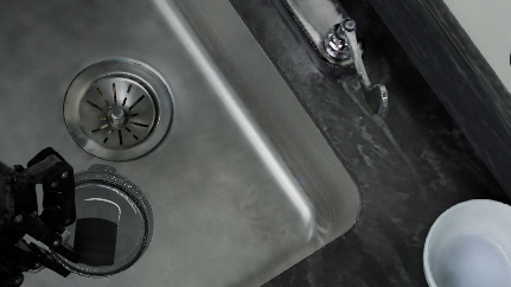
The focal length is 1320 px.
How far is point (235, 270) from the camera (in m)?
1.39
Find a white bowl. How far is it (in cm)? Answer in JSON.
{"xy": [487, 278], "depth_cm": 127.0}
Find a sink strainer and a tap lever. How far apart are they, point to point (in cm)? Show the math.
Sink strainer: pixel (108, 116), depth ≈ 144.9 cm
Tap lever: pixel (375, 94), depth ≈ 121.1 cm
Difference in the image plane ≈ 27.4 cm
Depth difference = 144.9 - 121.1 = 23.8 cm
Distance = √(difference in the image plane² + depth difference²) = √(27.4² + 23.8²) = 36.3 cm
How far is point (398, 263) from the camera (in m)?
1.27
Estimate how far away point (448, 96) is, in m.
1.30
